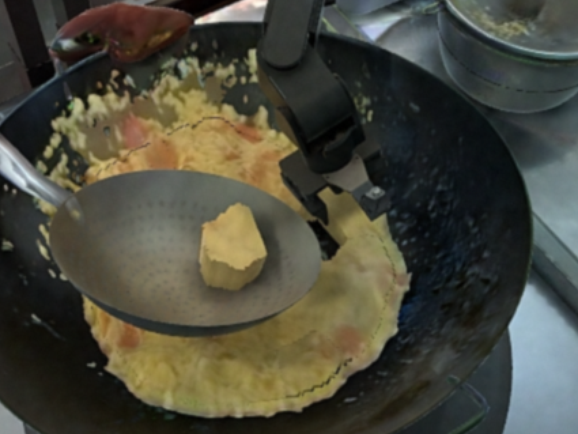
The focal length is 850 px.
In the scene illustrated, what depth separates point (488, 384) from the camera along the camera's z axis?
992 millimetres

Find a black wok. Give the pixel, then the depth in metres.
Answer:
(463, 203), 0.952 metres

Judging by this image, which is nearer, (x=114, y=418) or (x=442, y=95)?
(x=114, y=418)

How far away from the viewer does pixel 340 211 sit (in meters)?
1.008

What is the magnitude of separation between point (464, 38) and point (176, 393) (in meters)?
0.598

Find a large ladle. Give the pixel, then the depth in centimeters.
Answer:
(105, 248), 90.6 centimeters

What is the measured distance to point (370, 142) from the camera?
3.115 feet

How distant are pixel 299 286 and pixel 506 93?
0.478m

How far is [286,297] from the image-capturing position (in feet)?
2.833

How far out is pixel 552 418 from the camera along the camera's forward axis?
3.372ft

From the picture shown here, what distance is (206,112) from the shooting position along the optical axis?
1.080 meters

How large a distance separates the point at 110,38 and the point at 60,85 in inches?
3.19

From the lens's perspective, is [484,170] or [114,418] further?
[484,170]

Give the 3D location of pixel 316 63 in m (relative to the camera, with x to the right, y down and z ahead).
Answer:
(0.028, -0.158, 0.872)

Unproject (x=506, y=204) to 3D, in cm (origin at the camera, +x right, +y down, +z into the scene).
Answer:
(23.1, -1.3, 89.5)

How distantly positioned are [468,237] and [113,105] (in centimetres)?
45.7

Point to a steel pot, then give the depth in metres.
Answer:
[501, 67], 1.115 metres

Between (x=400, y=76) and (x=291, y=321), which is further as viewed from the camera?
(x=400, y=76)

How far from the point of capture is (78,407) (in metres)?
0.820

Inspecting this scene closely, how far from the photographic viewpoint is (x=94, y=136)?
3.398ft
